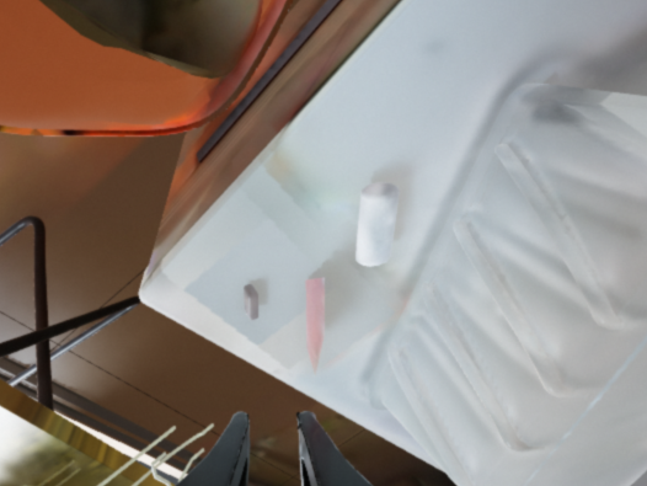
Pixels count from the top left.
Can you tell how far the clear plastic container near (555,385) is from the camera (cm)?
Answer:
15.8 cm
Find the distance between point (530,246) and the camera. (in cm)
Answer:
17.4 cm
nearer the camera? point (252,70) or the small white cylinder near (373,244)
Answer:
the small white cylinder near (373,244)
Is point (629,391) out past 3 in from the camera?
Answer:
yes
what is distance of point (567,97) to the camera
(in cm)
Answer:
18.3 cm
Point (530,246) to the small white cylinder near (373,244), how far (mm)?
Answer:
70 mm
